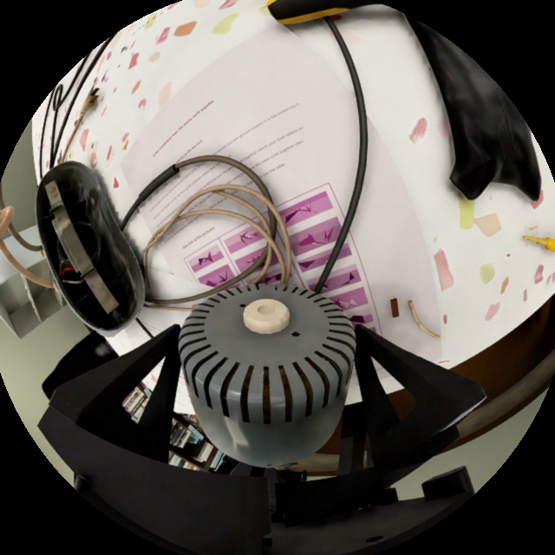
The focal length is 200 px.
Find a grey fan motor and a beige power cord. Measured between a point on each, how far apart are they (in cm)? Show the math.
Grey fan motor: at (269, 318), depth ≈ 8.5 cm
Beige power cord: at (285, 231), depth ≈ 11.5 cm
Gap in the image plane ≈ 4.5 cm
Depth gap = 11.5 - 8.5 = 3.0 cm
Total distance = √(gap in the image plane² + depth gap²) = √(4.5² + 3.0²) = 5.4 cm
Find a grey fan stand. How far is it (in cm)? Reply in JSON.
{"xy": [87, 235], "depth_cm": 15.8}
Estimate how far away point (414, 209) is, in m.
0.098
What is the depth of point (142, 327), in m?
0.218
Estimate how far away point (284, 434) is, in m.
0.064
